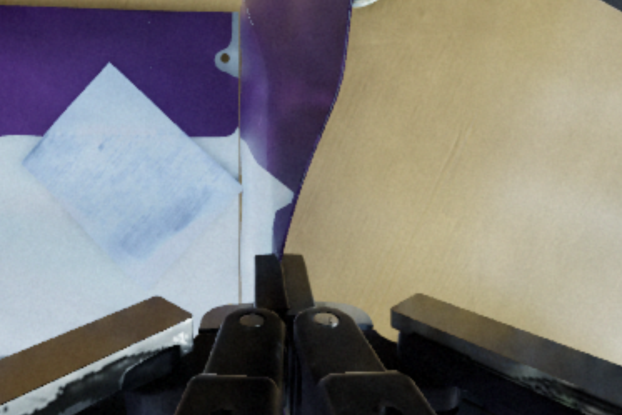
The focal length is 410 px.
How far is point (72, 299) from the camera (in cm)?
34.2
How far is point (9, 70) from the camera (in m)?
0.31
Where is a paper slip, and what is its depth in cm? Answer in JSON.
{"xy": [105, 137], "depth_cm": 32.4}
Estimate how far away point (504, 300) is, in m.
0.40
